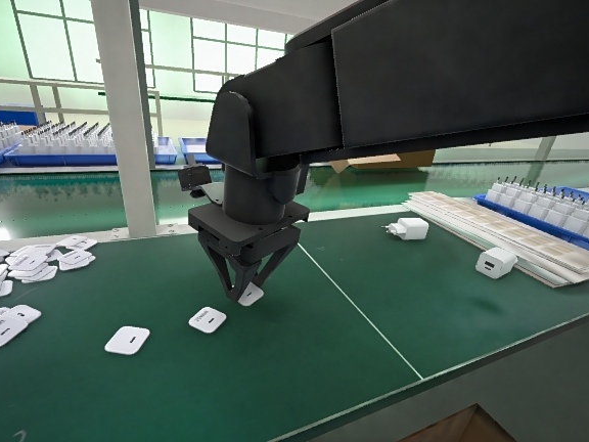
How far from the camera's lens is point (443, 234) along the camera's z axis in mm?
587

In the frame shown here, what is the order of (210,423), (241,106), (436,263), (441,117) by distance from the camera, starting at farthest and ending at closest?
(436,263), (210,423), (241,106), (441,117)

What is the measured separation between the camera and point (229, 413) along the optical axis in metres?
0.23

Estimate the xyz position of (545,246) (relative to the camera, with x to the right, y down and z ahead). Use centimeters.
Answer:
(45.9, 4.6, 55.2)

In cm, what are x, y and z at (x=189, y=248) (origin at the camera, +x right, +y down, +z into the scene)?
(-16.3, 4.2, 44.5)

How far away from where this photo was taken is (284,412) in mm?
232

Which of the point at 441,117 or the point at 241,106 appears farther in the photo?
the point at 241,106

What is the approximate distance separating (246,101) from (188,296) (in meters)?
0.25

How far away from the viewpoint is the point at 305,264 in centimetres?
43.6

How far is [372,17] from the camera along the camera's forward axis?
0.446 feet

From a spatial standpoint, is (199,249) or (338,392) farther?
(199,249)

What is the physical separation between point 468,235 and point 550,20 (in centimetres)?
55.2

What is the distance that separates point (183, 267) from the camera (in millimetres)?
397

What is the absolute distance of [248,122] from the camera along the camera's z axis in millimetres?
194

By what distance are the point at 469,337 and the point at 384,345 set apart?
0.342 feet

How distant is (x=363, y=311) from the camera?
1.158 ft

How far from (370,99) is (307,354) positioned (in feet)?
0.78

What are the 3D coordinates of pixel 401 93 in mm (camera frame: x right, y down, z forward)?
(49, -59, 137)

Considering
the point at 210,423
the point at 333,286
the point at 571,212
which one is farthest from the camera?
the point at 571,212

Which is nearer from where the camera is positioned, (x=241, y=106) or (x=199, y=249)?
(x=241, y=106)

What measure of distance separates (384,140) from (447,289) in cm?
34.2

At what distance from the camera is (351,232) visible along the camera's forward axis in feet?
1.82

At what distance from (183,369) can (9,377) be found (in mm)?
138
